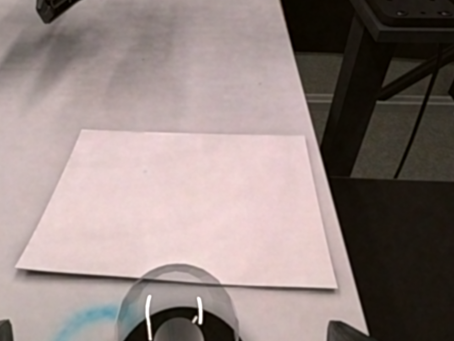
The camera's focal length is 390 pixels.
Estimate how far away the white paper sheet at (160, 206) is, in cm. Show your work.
True size ≈ 14.8 cm
Edge pixels: (48, 203), (320, 212)
Size in pixels = √((320 - 48)² + (212 - 203)²) = 272 px
Distance = focal length × true size / size in pixels = 390 × 14.8 / 272 = 21.2 cm
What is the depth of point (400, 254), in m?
0.39
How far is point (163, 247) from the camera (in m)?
0.19
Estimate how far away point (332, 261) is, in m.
0.19
